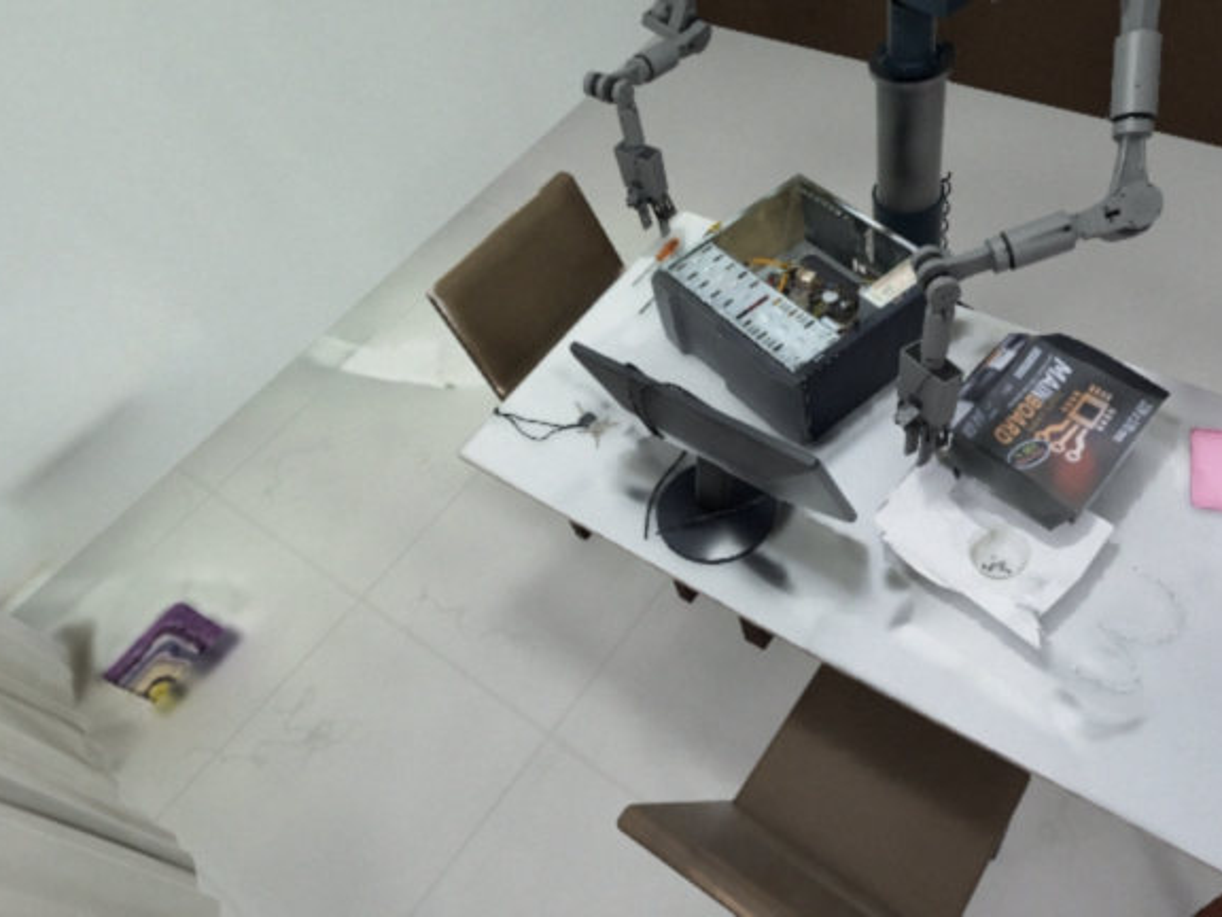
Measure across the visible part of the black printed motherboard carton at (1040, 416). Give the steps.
Actual span ≈ 29.1 cm
Edges: (972, 371), (1117, 468)
Span in pixels = √((1117 − 972)² + (468 − 371)²) = 174 px
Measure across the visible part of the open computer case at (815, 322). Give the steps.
Actual span ≈ 46.5 cm
Edges: (734, 216), (872, 396)
Span in pixels = √((872 − 734)² + (396 − 216)²) = 227 px
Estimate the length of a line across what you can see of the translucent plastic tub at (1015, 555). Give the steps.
Actual span ≈ 9.5 cm
Edges: (967, 551), (1031, 551)
Span in pixels = 1031 − 967 = 64 px
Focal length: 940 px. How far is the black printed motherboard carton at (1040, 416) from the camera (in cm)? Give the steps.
Depth = focal length × actual span ÷ span in pixels = 940 × 29.1 ÷ 174 = 157.2 cm
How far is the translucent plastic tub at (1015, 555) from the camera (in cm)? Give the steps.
Depth = focal length × actual span ÷ span in pixels = 940 × 9.5 ÷ 64 = 139.5 cm
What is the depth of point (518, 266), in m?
2.061
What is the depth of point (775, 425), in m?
1.754
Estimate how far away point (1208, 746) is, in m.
1.341
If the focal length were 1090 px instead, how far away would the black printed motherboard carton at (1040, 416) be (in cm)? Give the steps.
Depth = focal length × actual span ÷ span in pixels = 1090 × 29.1 ÷ 174 = 182.3 cm
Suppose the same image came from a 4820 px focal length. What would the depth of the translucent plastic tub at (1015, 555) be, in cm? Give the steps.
Depth = focal length × actual span ÷ span in pixels = 4820 × 9.5 ÷ 64 = 715.5 cm
